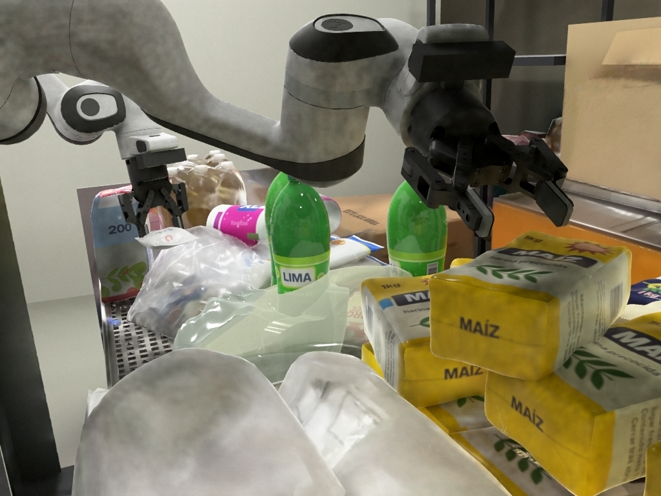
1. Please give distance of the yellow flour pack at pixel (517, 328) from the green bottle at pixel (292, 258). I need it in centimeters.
Roughly 62.5 cm.
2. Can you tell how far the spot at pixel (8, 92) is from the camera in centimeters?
That's 64.6 cm.
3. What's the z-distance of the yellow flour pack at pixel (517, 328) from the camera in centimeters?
40.6 cm, roughly.
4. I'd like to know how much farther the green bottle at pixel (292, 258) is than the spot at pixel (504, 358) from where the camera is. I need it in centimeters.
58.3 cm behind.
